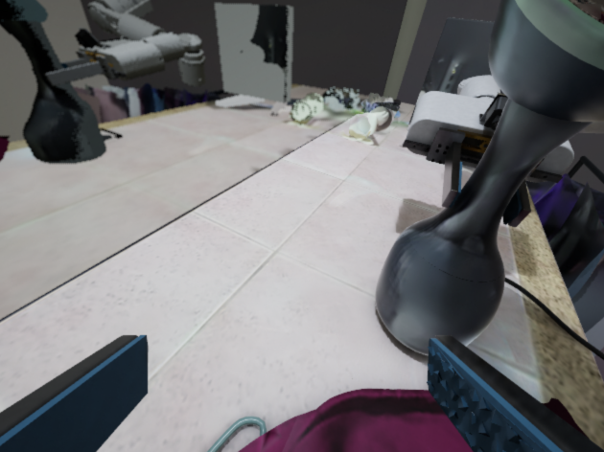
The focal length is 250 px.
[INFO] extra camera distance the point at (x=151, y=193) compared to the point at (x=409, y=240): 3.0 in
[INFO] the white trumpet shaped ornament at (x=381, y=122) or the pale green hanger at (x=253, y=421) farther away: the white trumpet shaped ornament
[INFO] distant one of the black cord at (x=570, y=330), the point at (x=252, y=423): the black cord at (x=570, y=330)
